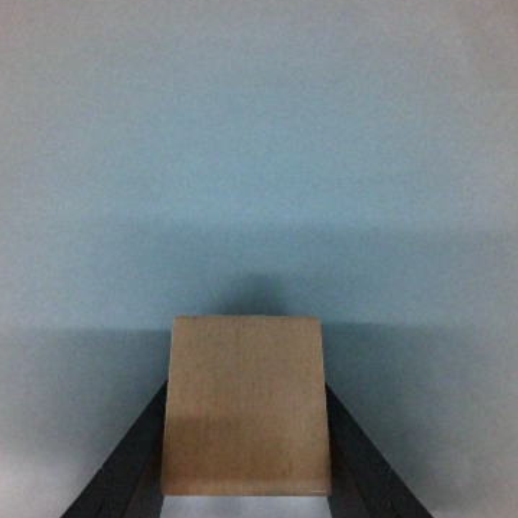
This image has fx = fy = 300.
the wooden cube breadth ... 4.4 centimeters
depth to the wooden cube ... 8.3 centimeters
